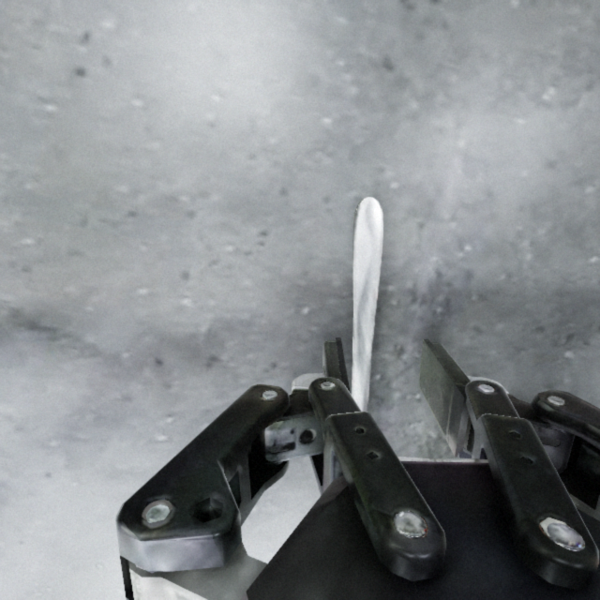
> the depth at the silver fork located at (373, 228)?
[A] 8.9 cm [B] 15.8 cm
[B]
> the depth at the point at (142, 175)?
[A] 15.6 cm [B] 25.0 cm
[A]
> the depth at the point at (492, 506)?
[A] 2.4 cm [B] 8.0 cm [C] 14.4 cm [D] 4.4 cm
[B]
